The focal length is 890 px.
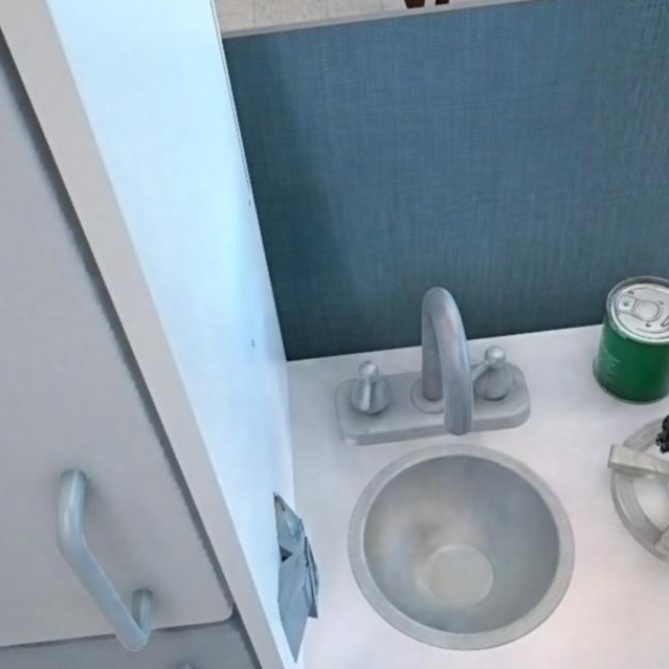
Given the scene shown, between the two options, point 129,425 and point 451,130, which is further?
point 451,130

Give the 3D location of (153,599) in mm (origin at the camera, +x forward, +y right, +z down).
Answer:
(412, -84, 122)

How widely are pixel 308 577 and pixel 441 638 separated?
0.14 meters

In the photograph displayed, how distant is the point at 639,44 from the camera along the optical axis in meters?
0.58

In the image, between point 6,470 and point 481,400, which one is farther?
point 481,400

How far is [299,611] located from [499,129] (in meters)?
0.35

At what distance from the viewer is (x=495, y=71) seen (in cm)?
59.4

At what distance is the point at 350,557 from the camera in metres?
0.65

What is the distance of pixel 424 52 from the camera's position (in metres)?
0.58

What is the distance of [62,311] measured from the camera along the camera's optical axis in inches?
10.30

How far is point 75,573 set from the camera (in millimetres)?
323

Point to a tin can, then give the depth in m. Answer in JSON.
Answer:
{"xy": [628, 348], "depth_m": 0.673}

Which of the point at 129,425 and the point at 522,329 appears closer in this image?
the point at 129,425

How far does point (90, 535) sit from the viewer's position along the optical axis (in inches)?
14.27

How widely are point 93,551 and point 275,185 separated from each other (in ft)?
1.17

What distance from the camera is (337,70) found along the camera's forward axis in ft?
1.93

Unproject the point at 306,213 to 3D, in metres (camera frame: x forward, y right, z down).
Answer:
(0.683, -0.022, -0.094)

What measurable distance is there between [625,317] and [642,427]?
87mm

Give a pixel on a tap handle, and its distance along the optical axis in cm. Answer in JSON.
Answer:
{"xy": [366, 396], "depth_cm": 67.6}

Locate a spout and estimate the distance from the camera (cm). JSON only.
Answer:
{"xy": [450, 347], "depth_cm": 57.0}
